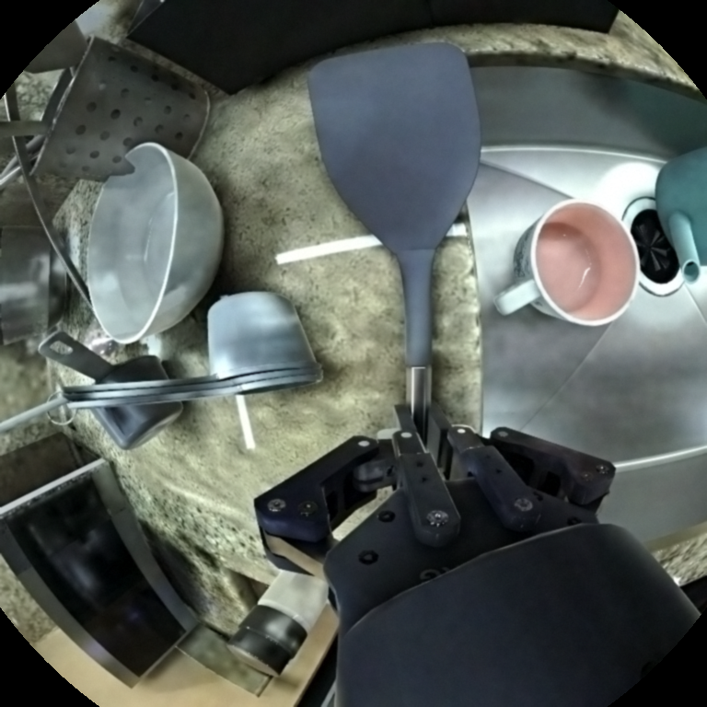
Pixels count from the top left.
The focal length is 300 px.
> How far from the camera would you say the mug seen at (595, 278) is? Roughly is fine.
23 centimetres.
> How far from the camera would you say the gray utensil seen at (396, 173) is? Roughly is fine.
14 centimetres.
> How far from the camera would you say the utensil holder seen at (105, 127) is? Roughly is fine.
11 centimetres.
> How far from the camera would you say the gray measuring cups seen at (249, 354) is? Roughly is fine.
14 centimetres.
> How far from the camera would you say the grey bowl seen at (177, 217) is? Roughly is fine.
13 centimetres.
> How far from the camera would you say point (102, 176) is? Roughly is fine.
15 centimetres.
